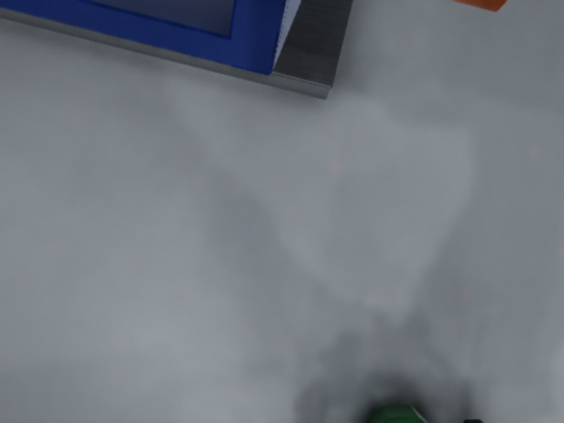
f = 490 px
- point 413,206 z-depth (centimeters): 19
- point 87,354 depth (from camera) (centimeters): 18
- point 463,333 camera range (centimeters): 19
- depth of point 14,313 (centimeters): 18
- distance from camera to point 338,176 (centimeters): 19
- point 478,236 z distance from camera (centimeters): 19
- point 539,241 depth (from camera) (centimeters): 19
